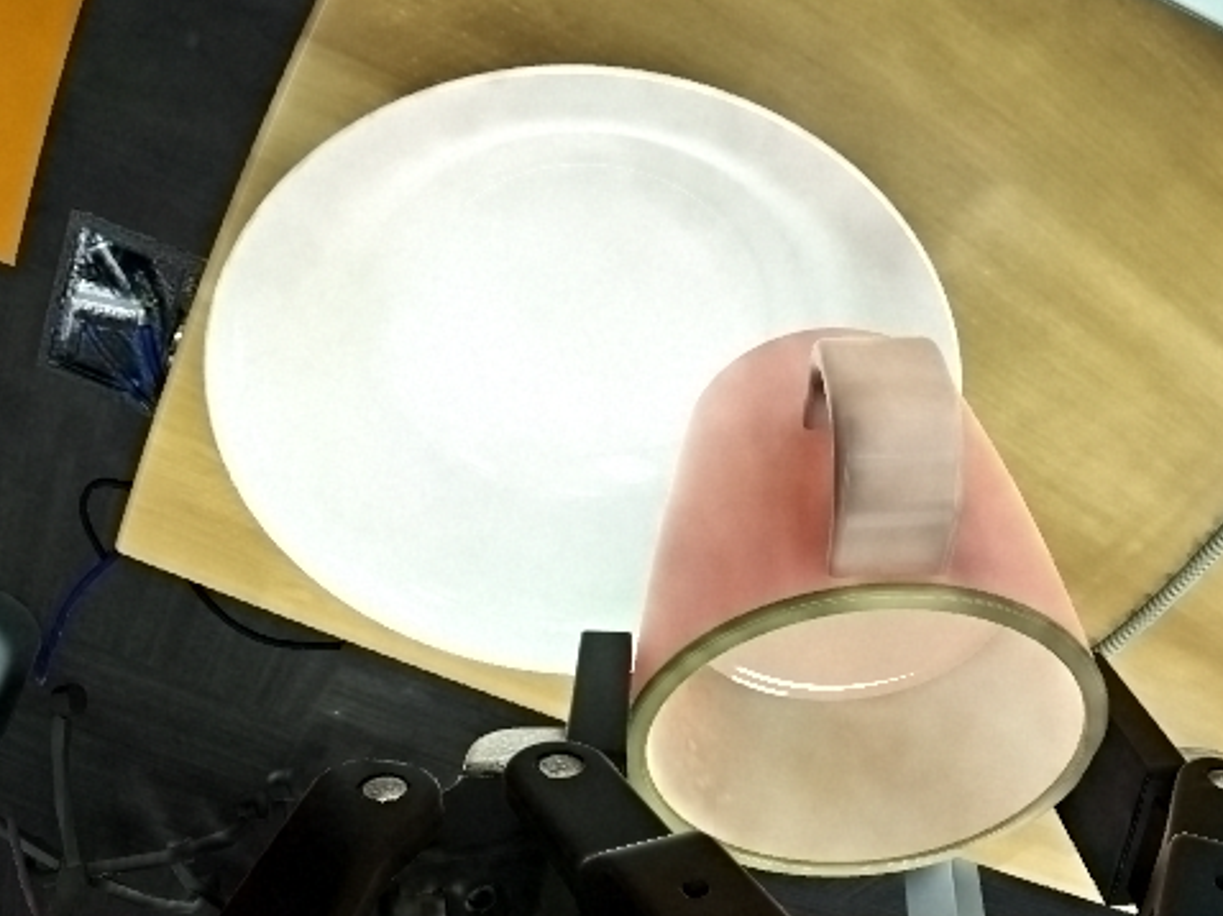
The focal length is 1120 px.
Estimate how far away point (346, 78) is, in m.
0.218
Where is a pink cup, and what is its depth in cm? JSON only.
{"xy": [953, 694], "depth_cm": 17.7}
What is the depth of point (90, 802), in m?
1.837
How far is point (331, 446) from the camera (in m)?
0.253
